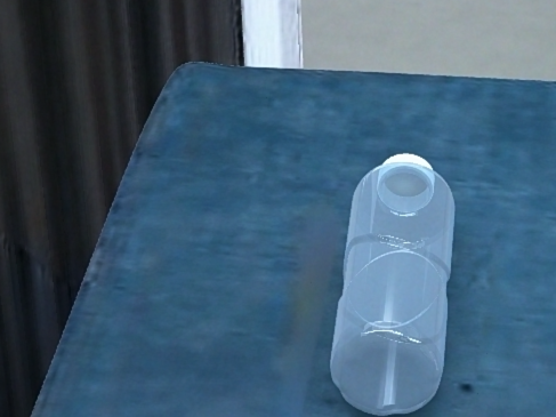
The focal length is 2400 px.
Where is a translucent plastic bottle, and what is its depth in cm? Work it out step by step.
Pixel: (375, 329)
Edge pixels: (343, 281), (446, 295)
Size in the image = sqrt((446 - 343)**2 + (295 - 281)**2) = 104 px
Real size ~ 5.3 cm
Depth = focal length * real size / size in the image = 2400 * 5.3 / 104 = 122.3 cm
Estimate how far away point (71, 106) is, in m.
1.79
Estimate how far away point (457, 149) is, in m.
1.38
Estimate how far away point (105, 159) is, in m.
1.84
